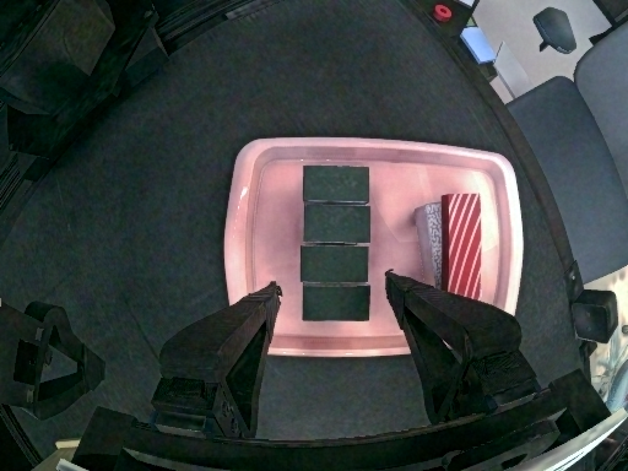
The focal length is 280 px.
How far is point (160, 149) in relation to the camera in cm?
20.0

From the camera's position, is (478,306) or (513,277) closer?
(478,306)

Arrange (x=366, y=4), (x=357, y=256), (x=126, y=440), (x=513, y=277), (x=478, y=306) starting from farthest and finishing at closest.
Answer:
(x=366, y=4) → (x=513, y=277) → (x=357, y=256) → (x=478, y=306) → (x=126, y=440)

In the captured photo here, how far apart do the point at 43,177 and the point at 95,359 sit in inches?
8.73

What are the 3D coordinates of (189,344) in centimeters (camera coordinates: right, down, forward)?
(-3.7, 3.2, 7.4)

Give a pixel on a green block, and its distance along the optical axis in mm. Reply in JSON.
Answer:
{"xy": [326, 228], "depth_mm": 158}

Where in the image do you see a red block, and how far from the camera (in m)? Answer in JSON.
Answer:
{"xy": [455, 253], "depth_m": 0.160}

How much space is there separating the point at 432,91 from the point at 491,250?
0.14 m

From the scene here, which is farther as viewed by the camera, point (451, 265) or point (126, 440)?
point (451, 265)

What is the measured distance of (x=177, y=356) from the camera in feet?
0.23

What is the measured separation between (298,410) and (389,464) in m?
0.17

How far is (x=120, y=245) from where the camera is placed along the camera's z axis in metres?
0.20

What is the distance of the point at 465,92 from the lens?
0.661 feet

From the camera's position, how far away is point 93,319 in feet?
0.64

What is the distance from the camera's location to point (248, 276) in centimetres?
18.8

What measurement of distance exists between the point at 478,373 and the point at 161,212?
220mm

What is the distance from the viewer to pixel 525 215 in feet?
0.65

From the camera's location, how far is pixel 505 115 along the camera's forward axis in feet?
0.66

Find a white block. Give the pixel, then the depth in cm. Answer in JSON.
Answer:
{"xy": [427, 221], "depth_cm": 17.3}

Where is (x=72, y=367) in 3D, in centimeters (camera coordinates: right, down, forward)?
(-24.7, 13.5, 19.5)
